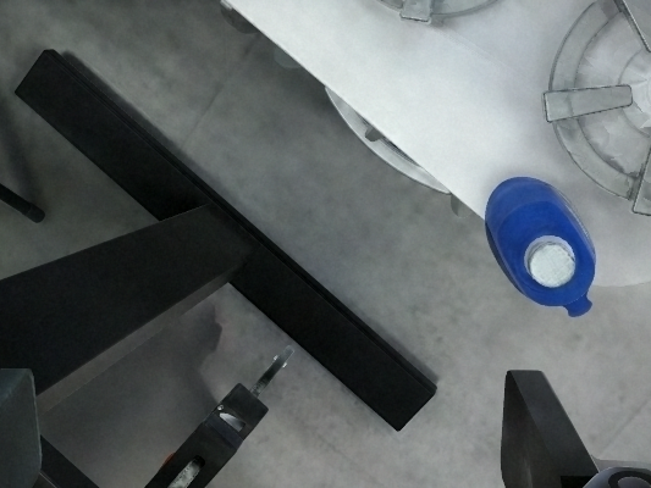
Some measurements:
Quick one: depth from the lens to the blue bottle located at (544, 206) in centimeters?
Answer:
Around 41.4 cm.
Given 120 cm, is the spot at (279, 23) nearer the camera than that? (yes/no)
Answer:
Yes.
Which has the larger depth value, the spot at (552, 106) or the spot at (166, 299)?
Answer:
The spot at (166, 299).
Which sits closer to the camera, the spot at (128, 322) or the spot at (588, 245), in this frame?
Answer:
The spot at (588, 245).
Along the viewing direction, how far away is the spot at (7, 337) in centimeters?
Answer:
Around 49.6 cm.
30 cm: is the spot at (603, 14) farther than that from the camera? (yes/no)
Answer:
Yes.
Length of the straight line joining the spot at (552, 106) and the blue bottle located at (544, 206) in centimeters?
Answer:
Around 8.3 cm.
